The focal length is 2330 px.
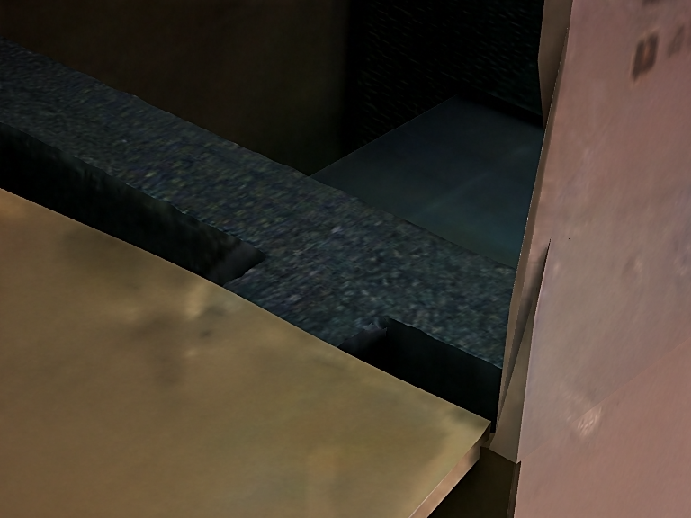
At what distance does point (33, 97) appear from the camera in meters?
0.642

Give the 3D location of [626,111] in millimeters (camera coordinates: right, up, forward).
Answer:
(55, 29, 456)

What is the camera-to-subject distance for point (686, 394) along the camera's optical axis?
0.535 metres

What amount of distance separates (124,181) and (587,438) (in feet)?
0.533

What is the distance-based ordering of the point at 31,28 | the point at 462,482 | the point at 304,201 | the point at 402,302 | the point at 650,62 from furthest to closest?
the point at 31,28, the point at 304,201, the point at 402,302, the point at 462,482, the point at 650,62

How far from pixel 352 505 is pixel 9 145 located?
20.3 cm

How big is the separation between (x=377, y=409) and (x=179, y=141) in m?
0.155

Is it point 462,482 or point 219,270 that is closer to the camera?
point 462,482

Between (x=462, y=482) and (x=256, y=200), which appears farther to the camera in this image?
(x=256, y=200)

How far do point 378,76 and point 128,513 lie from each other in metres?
0.424

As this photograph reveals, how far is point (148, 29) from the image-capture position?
78.1 centimetres

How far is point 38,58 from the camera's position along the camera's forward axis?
26.05 inches

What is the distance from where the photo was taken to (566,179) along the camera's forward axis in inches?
17.67

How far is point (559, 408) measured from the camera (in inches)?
19.13

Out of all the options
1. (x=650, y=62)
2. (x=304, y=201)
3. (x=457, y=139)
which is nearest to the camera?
(x=650, y=62)

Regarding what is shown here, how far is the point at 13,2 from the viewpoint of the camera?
2.367ft

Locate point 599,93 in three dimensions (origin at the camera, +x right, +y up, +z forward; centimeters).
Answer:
(4.8, 3.2, 44.5)

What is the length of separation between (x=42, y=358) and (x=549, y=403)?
11.2 cm

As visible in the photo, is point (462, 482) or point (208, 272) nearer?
point (462, 482)

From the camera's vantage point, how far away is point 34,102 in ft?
2.097

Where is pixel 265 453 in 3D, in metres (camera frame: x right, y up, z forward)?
(-0.016, -0.040, 0.483)

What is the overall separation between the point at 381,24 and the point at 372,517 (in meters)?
0.418

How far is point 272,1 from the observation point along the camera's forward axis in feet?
2.722
